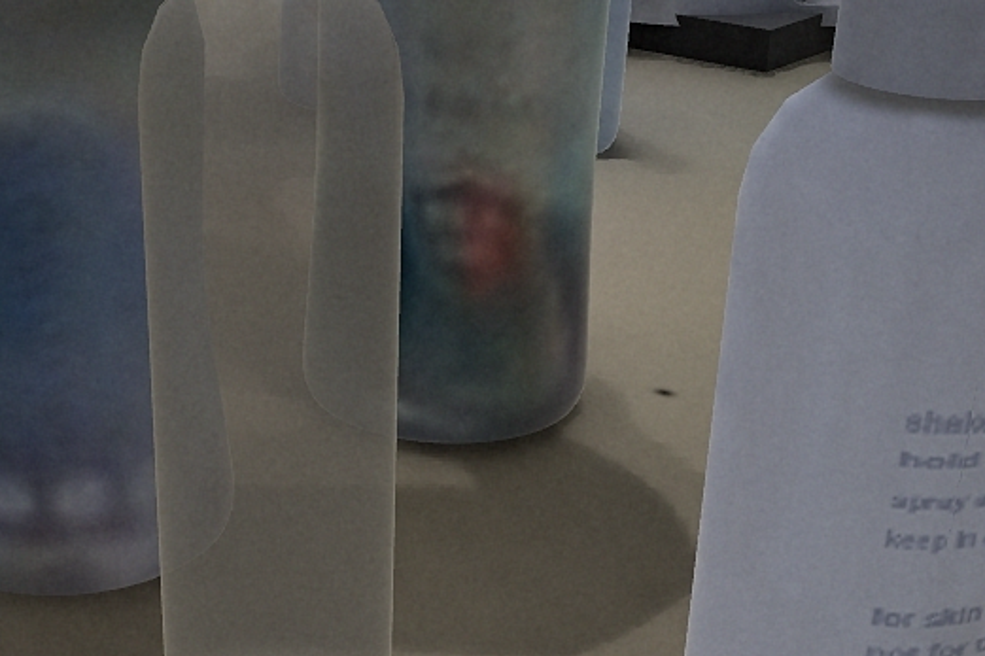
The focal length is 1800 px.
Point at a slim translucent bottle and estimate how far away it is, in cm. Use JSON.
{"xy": [271, 507], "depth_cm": 18.7}
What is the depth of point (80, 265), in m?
0.366
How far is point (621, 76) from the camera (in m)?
0.693
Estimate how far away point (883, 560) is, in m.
0.185
